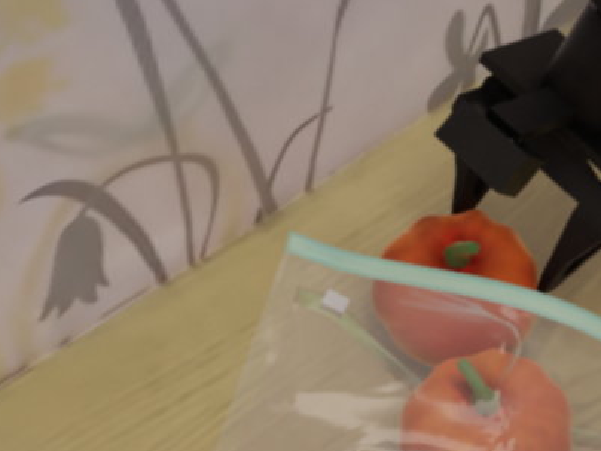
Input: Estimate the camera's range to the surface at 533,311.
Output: 101.1 cm
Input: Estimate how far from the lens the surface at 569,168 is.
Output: 107.0 cm
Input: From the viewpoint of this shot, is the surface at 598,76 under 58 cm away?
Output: no
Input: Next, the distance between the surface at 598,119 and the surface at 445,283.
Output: 11.0 cm
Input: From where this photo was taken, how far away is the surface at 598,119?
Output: 105.9 cm
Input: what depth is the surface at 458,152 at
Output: 101.6 cm
